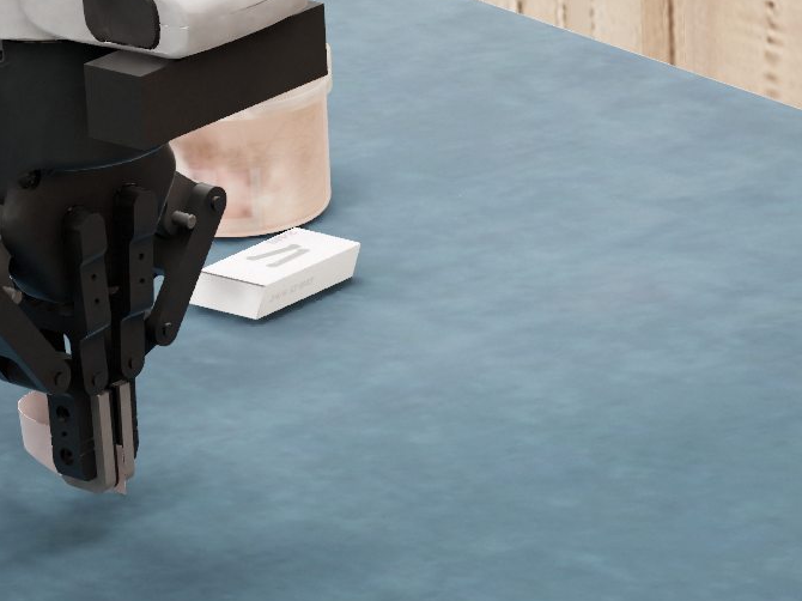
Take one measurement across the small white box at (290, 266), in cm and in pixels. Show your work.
Actual span ≈ 6.5 cm
Opposite edges: (202, 306), (349, 240)
Apparent span = √((349 - 202)² + (306 - 240)²) = 161 px
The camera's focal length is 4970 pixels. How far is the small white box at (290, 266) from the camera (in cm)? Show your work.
Distance from the camera = focal length × actual span / apparent span = 4970 × 6.5 / 161 = 200.7 cm
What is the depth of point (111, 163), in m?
1.656
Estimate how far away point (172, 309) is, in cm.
172.6
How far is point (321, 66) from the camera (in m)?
1.655
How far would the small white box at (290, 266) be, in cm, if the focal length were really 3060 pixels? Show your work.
Distance from the camera = focal length × actual span / apparent span = 3060 × 6.5 / 161 = 123.5 cm
